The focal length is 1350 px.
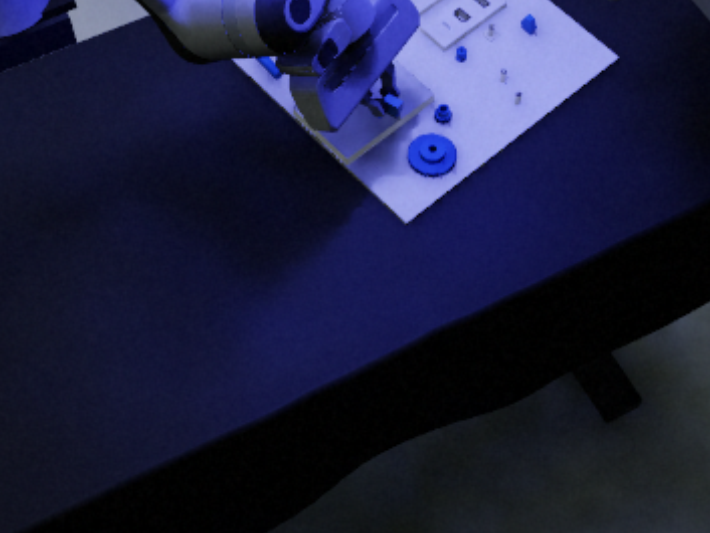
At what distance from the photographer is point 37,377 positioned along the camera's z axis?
61.40 inches

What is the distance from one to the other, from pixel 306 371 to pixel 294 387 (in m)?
0.024

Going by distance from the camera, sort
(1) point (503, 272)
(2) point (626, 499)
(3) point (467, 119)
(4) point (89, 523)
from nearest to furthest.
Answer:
(4) point (89, 523), (1) point (503, 272), (3) point (467, 119), (2) point (626, 499)

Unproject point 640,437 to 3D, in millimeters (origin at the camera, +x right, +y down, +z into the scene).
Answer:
(493, 295, 2313)

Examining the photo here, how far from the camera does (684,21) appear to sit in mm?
1808

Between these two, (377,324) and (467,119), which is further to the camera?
(467,119)

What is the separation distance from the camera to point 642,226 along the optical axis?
165.1cm

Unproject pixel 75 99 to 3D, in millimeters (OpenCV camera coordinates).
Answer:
(-360, -215, 1750)

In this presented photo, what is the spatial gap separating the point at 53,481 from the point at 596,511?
106.7 cm

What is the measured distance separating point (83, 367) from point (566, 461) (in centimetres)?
101.4

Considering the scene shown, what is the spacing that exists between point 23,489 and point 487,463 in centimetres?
99.8

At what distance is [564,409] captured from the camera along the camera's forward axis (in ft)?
7.677

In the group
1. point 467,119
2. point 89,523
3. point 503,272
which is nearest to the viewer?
point 89,523

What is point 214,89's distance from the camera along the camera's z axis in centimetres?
175.7

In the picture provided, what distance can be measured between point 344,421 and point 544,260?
310mm

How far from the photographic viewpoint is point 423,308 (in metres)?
1.594

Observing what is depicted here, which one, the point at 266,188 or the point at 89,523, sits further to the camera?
the point at 266,188

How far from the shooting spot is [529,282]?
161.3cm

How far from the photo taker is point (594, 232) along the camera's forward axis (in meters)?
1.647

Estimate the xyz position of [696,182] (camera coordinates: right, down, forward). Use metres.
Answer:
(0.429, -0.106, 1.682)

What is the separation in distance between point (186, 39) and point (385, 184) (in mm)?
332

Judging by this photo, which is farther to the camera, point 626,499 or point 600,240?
point 626,499

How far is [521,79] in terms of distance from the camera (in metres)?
1.756
